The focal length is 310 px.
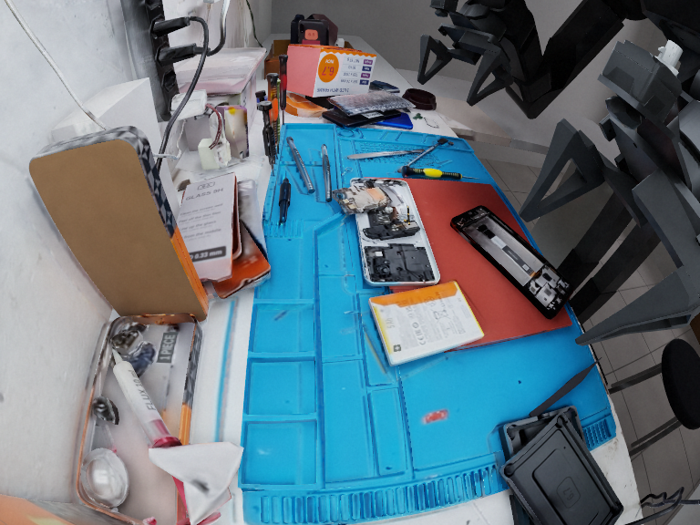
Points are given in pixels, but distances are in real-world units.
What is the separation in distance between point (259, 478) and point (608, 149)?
50.87 inches

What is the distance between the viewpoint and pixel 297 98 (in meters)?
0.553

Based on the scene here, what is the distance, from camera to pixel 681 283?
8.1 centimetres

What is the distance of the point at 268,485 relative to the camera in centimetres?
16.1

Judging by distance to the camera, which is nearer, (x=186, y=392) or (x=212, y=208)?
(x=186, y=392)

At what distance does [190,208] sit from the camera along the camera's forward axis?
30.4 centimetres

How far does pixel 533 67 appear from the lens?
42.2cm

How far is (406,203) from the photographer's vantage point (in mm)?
364

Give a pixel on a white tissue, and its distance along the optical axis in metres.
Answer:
(205, 475), 0.138 metres

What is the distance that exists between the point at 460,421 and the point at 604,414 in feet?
0.553

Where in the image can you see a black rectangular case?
(550, 491)

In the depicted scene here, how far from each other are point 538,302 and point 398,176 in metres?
0.251

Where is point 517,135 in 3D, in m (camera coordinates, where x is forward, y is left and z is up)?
(0.633, -0.407, 0.310)

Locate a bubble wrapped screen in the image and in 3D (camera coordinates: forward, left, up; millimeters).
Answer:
(377, 103), at (532, -53, 302)

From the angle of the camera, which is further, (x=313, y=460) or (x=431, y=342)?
(x=431, y=342)

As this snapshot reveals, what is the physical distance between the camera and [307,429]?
0.652 feet

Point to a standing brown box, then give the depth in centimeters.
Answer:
[86, 179], 12.5 centimeters

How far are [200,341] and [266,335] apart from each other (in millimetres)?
57

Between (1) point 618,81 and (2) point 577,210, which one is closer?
(1) point 618,81

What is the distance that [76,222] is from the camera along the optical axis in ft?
0.471

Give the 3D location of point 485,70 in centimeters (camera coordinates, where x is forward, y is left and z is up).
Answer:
(31.2, -17.1, 24.2)
